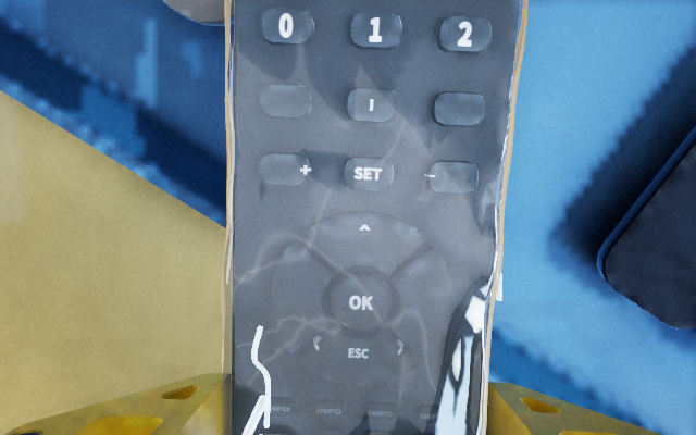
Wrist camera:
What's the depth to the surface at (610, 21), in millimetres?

125

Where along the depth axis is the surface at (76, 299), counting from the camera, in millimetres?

157

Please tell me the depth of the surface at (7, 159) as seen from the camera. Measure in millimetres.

147

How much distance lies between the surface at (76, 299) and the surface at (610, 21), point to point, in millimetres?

200

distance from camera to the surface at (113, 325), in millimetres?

159

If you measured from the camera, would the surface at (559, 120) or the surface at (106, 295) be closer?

surface at (559, 120)

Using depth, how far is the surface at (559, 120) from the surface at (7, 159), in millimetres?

184

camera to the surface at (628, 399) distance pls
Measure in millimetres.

150

